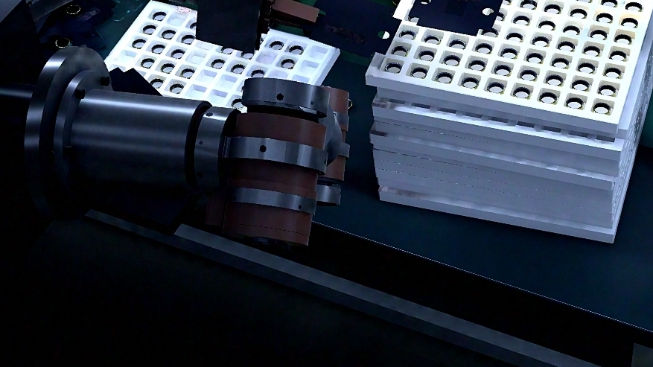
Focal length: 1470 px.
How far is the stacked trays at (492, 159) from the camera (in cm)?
200.1
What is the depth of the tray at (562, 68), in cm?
202.3
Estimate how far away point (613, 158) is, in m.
1.901
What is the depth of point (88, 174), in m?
1.436
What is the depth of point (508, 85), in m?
1.920
